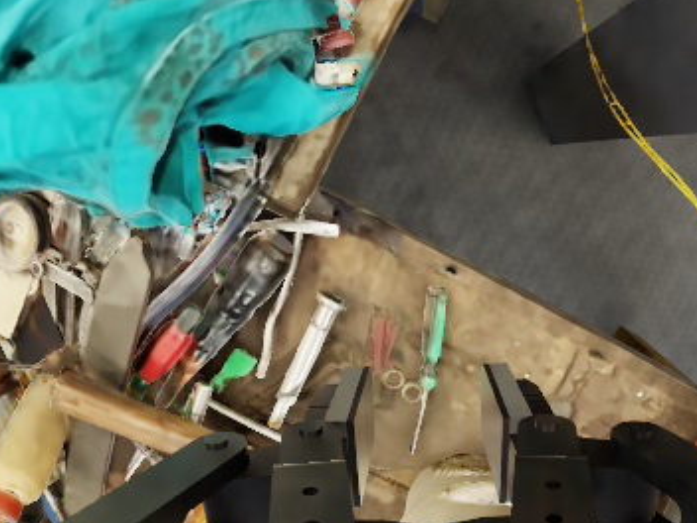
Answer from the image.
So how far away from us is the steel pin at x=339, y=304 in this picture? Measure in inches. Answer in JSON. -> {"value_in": 13}
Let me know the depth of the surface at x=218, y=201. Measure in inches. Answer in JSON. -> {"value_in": 13}
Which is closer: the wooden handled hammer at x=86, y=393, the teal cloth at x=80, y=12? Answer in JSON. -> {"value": "teal cloth"}
